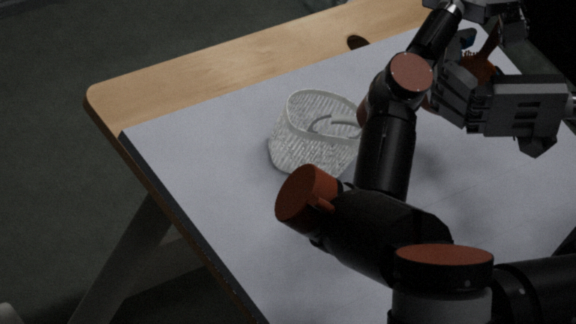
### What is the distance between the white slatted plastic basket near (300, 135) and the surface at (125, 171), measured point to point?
0.84 m

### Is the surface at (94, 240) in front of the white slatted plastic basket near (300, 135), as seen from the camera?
No

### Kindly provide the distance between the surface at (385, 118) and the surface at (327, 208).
0.23 m

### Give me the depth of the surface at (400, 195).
3.05 m

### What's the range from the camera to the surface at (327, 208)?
2.93 m

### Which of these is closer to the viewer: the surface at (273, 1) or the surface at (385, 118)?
The surface at (385, 118)

